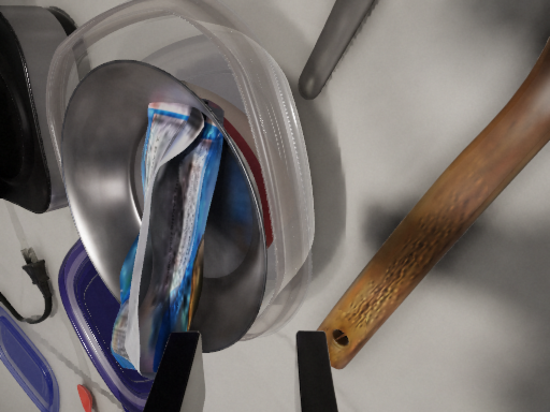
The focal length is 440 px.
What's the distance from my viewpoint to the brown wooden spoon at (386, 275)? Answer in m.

0.196 meters

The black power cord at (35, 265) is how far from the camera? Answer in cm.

44.3 centimeters

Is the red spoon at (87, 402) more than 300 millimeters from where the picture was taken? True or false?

True

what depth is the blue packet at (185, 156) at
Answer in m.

0.184 meters

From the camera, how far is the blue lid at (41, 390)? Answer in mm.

581 millimeters

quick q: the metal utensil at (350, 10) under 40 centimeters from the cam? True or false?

True

